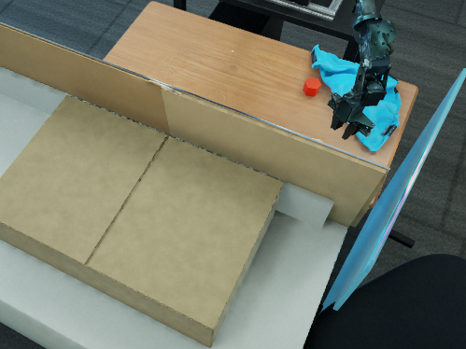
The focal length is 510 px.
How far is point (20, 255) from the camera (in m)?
1.067
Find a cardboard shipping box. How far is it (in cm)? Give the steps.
Location: (114, 237)
Edge pixels: (20, 152), (249, 266)
Size in the image = √((249 - 20)² + (266 - 152)²) = 256 px
Physical size ≈ 50.4 cm
Depth = focal length × physical size / size in the image = 510 × 50.4 / 256 = 100.4 cm
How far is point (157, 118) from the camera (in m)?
1.052
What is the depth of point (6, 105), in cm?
127.9
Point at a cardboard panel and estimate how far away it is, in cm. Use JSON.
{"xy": [336, 178], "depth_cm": 91.2}
